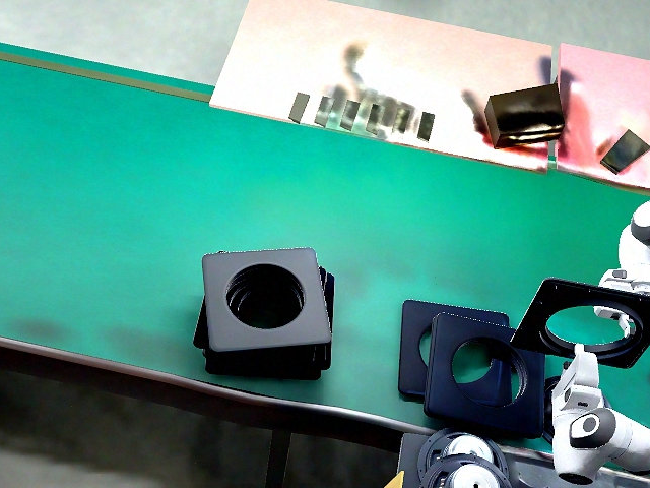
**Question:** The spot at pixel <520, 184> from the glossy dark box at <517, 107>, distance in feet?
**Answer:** Around 0.8 feet

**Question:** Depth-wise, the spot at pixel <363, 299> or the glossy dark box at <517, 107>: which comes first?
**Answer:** The spot at pixel <363, 299>

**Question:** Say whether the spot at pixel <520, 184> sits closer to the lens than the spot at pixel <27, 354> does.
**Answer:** No

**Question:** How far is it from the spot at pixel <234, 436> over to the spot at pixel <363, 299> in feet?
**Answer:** Around 2.5 feet

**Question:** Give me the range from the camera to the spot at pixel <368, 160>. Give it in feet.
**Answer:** Around 8.6 feet

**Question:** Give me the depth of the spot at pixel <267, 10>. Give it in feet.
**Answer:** Around 9.8 feet

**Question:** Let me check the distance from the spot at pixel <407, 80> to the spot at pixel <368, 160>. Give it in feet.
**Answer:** Around 1.2 feet

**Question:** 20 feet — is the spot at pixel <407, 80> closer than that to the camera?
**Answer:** Yes

